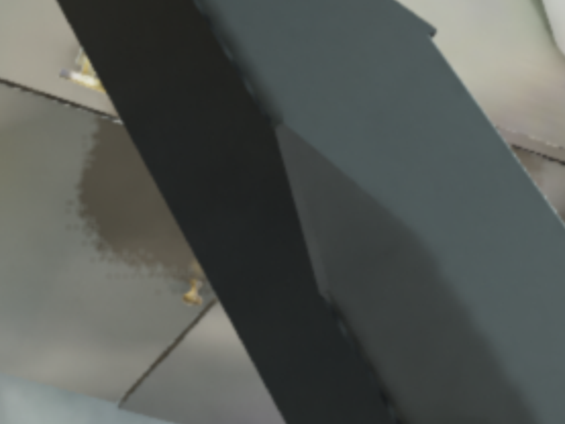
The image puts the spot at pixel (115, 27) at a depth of three hundred eighty-two millimetres.
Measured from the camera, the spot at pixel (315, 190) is three hundred nineteen millimetres away.
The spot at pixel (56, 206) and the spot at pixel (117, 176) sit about ninety-eight millimetres from each other.
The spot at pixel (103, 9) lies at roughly three hundred eighty-six millimetres from the camera.
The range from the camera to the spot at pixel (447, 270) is three hundred ten millimetres.
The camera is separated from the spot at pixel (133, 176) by nine hundred sixty-two millimetres.
